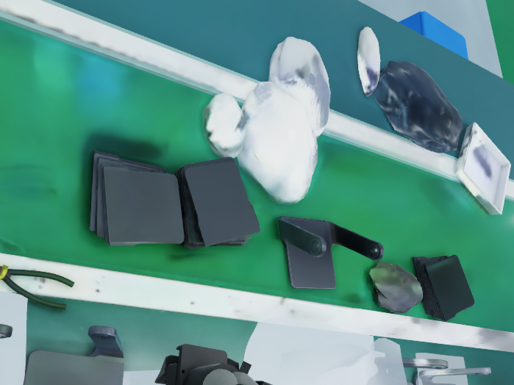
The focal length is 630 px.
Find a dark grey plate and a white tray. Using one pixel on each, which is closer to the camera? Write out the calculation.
Dark grey plate: at (139, 211), depth ~ 105.5 cm
White tray: at (476, 150), depth ~ 185.2 cm
Comparison: 105.5 < 185.2
Answer: dark grey plate
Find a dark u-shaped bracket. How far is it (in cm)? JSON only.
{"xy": [309, 242], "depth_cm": 118.1}
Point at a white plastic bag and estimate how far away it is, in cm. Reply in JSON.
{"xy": [299, 118], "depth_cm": 133.2}
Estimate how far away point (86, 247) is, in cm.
101.1
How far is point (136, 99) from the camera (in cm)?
117.6
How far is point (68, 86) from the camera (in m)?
1.095
